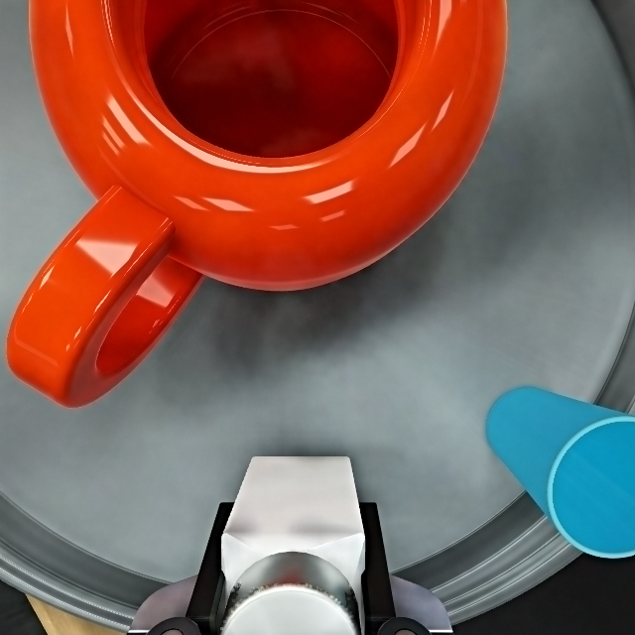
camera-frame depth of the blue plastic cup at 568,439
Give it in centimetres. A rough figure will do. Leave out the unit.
12
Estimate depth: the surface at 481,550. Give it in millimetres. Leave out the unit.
173
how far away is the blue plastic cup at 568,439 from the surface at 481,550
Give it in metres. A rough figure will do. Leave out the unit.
0.08
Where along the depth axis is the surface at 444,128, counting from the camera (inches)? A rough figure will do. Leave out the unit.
3
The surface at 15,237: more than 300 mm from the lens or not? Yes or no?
No
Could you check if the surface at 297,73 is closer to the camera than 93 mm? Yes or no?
No
